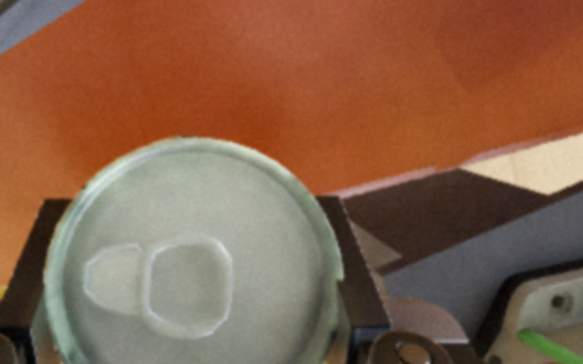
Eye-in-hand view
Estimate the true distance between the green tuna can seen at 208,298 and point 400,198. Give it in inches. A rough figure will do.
Around 19 inches
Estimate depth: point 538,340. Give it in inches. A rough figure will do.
Around 14 inches
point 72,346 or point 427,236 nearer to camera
Point 72,346
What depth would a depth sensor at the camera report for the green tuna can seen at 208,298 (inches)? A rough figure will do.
Around 4 inches
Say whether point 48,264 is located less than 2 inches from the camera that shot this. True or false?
False
